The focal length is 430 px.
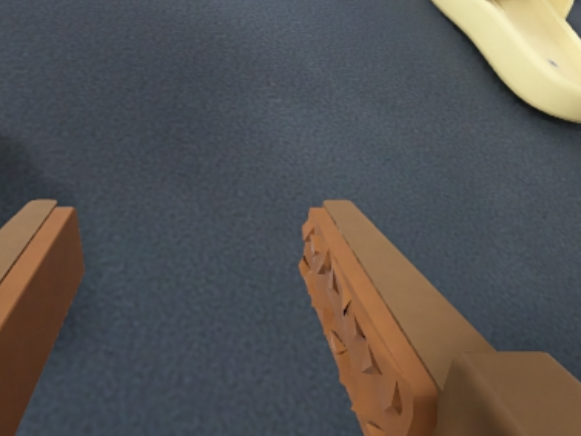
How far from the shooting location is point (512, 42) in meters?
0.37

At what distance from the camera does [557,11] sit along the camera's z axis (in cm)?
44.3

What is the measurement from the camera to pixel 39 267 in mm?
45

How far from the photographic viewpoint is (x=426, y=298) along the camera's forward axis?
4.8 centimetres

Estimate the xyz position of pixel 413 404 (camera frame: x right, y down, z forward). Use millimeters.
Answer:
(9, 15, 38)

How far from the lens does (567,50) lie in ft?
1.38

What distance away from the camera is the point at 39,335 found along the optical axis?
0.04 metres

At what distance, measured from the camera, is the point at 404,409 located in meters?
0.04

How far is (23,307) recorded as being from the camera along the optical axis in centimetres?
4.0

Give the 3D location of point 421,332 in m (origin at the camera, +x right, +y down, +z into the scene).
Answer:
(0.011, 0.010, 0.043)

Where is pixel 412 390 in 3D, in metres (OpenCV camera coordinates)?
(0.008, 0.013, 0.038)

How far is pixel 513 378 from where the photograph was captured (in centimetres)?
3.4
